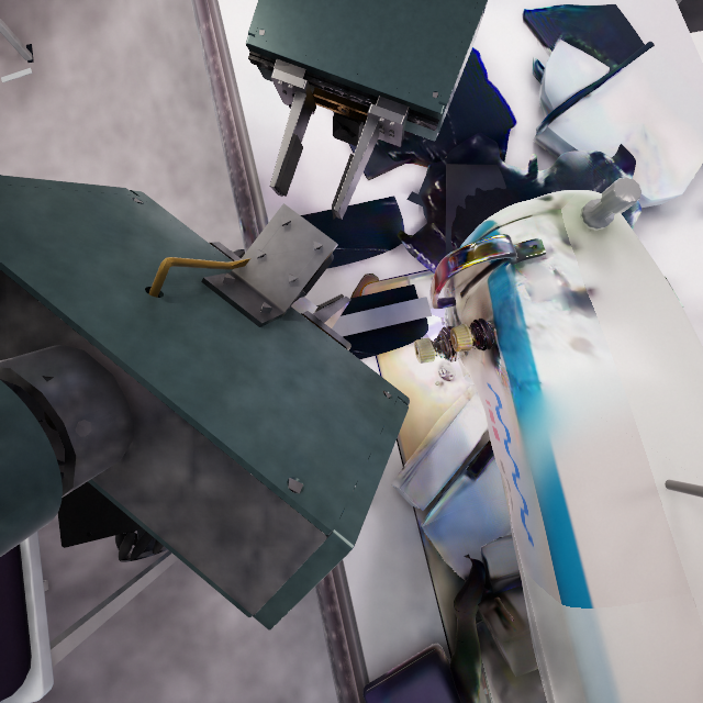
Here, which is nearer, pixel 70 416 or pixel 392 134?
pixel 70 416

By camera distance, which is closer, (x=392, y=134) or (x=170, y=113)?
(x=392, y=134)

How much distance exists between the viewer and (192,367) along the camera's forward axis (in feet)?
0.34

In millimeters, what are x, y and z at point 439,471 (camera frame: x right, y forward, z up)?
(87, 386, -119)

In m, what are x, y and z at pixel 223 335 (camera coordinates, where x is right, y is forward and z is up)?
(-0.040, 0.123, 0.005)

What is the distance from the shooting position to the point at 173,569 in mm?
1073

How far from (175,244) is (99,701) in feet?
4.65

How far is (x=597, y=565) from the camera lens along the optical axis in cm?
18.4

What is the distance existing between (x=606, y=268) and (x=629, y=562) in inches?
5.64

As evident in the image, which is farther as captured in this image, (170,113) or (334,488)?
(170,113)

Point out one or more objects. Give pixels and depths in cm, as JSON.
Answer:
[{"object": "black fabric panel", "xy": [388, 335], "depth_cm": 41.8}]

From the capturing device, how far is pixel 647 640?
6.95 inches

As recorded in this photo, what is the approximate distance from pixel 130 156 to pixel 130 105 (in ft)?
0.61

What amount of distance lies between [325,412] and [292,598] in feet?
0.16

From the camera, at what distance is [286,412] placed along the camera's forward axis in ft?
0.36

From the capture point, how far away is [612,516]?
186mm

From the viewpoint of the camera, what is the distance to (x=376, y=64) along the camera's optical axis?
272 mm

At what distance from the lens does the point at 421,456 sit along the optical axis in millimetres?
390
